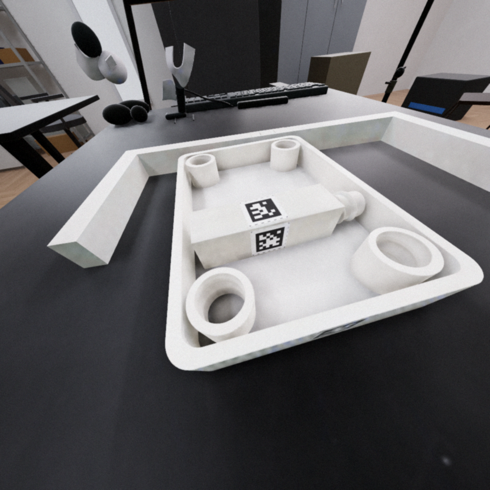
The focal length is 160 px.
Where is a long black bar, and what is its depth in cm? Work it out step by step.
Pixel: (284, 98)
Edges: (237, 105), (288, 99)
Apparent span = sqrt((288 - 237)^2 + (105 - 99)^2) = 51 px
Physical span: about 13.9 cm
Depth = focal length * physical span / apparent span = 160 * 13.9 / 51 = 43.6 cm
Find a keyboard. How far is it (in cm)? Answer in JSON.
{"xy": [217, 99], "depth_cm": 46.9}
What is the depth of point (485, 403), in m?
0.069
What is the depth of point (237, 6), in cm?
82.1
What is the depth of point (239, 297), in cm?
10.0
